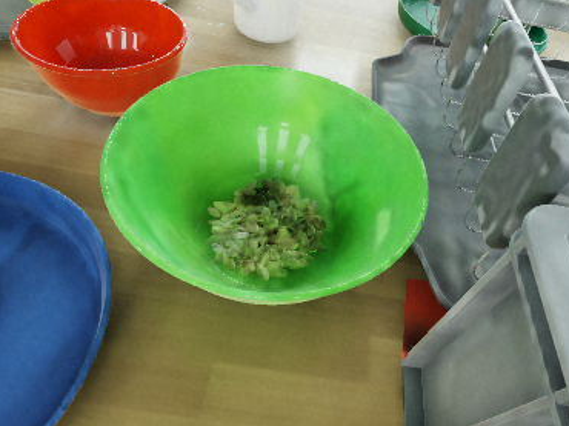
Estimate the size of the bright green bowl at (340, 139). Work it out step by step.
True size ≈ 15.7 cm
Opposite edges: (101, 184), (427, 184)
Size in pixels = 427 − 101 = 326 px
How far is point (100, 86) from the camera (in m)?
0.244
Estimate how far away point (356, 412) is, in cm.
18.9
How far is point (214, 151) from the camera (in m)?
0.249
